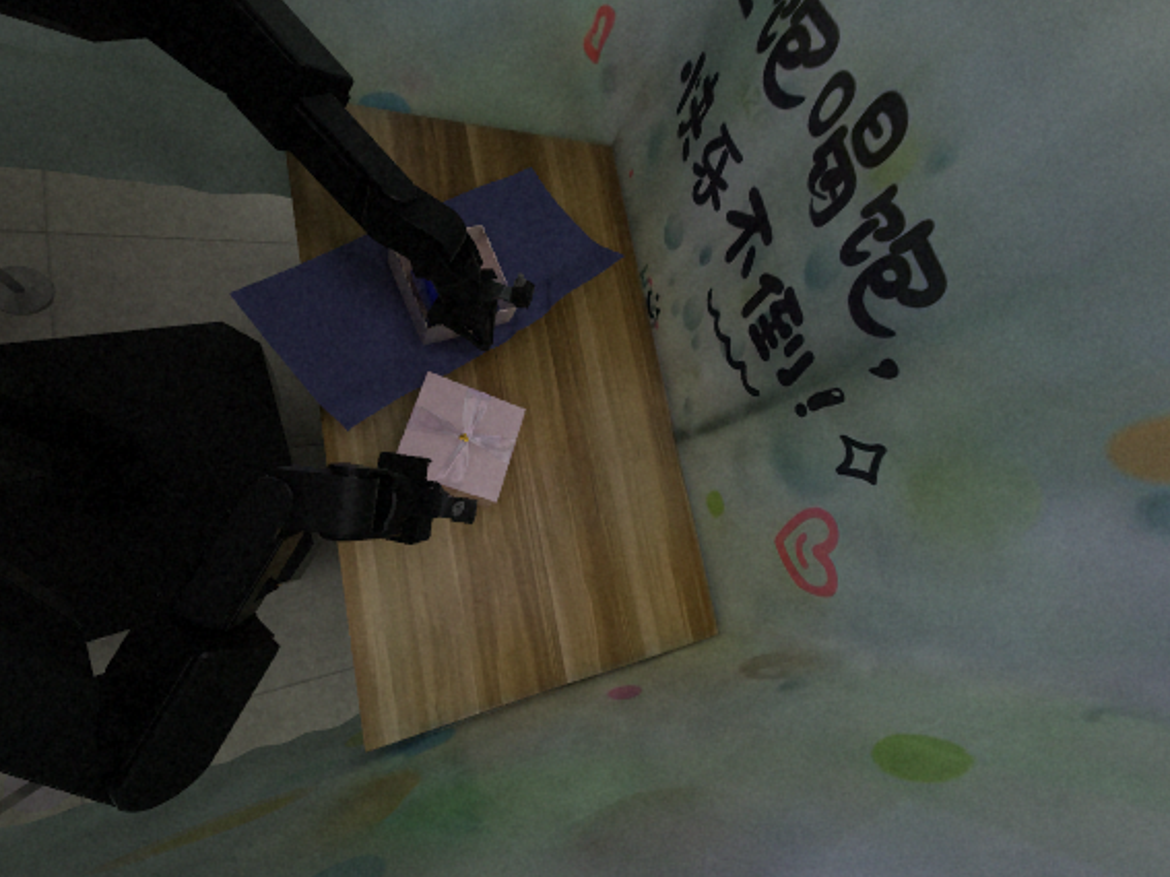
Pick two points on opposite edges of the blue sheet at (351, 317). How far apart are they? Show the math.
Actual size ≈ 26.2 cm
Edges: (305, 262), (412, 390)
Apparent size = √((412 - 305)² + (390 - 262)²) = 167 px
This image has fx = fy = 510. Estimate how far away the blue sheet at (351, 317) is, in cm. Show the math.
Depth = focal length · actual size / apparent size = 510 · 26.2 / 167 = 80.0 cm
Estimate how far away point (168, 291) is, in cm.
134.2
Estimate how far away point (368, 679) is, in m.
0.706
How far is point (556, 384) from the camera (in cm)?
91.6
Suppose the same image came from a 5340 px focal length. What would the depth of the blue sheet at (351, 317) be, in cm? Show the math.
Depth = focal length · actual size / apparent size = 5340 · 26.2 / 167 = 837.8 cm
